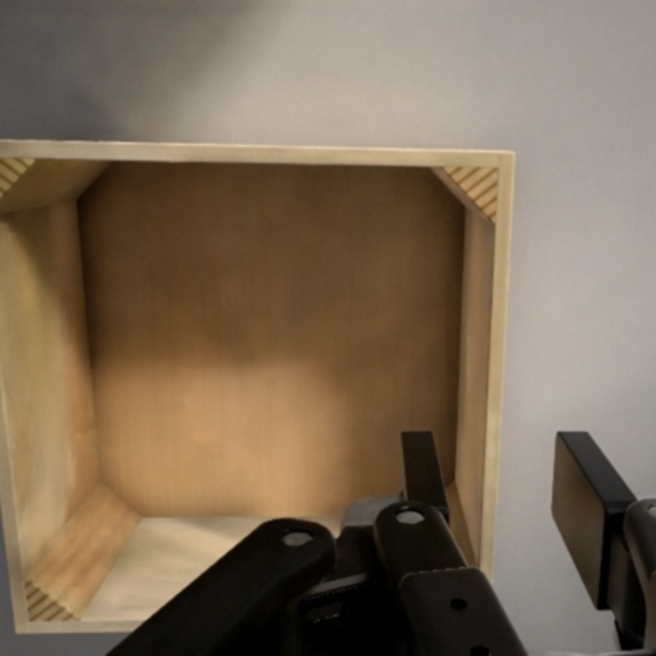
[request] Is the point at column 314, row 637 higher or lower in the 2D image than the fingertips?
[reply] Lower.
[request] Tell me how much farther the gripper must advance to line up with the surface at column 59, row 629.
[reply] About 27 mm.
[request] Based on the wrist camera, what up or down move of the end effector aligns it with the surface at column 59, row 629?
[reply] Down: 55 mm.
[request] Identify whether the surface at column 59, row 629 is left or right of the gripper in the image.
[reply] Left.
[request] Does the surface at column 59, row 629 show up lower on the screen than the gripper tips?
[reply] Yes.
